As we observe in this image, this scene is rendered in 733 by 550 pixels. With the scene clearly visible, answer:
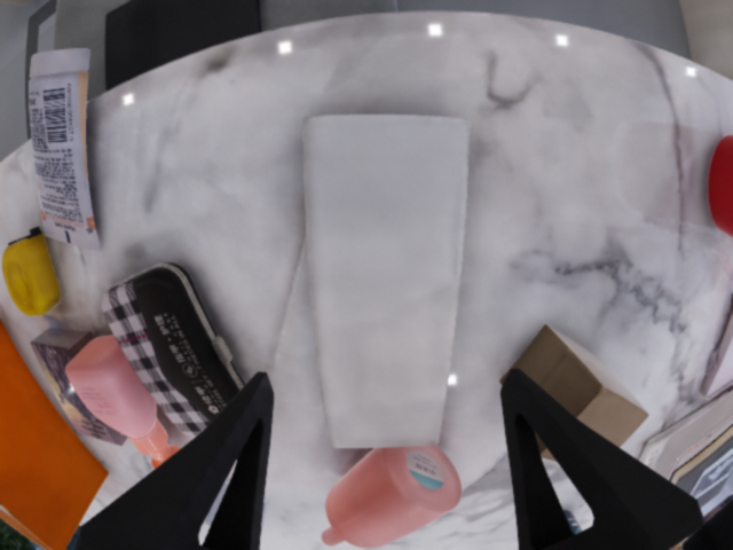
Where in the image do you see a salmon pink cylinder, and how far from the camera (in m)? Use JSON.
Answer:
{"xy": [367, 505], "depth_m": 0.145}

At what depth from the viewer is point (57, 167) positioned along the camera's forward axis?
0.105m

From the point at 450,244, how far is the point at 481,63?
0.079 m

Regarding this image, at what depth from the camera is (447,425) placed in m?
0.180

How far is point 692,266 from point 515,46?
0.180 meters

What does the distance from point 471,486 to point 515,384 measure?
0.551 ft

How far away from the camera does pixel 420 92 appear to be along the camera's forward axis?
4.63 inches

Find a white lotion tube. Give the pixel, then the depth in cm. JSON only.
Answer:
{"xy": [68, 127], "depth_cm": 9.8}

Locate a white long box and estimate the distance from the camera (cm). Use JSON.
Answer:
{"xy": [377, 321], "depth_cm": 12.3}

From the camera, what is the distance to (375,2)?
24.5 cm

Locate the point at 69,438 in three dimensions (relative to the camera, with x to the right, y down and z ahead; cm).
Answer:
(-27.4, 15.1, 19.1)

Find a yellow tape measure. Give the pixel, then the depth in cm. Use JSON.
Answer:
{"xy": [33, 284], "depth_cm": 12.6}

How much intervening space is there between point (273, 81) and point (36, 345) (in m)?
0.221

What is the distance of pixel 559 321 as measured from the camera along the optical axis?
0.155m

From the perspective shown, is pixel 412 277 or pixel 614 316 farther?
pixel 614 316

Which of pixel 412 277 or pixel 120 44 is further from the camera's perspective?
pixel 120 44

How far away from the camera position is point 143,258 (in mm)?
142

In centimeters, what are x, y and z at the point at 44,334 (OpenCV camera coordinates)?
(-22.3, 4.1, 14.9)

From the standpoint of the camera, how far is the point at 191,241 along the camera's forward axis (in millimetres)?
139

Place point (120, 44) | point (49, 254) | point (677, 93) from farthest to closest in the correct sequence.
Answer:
point (120, 44), point (49, 254), point (677, 93)

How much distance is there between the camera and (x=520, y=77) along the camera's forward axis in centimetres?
11.3
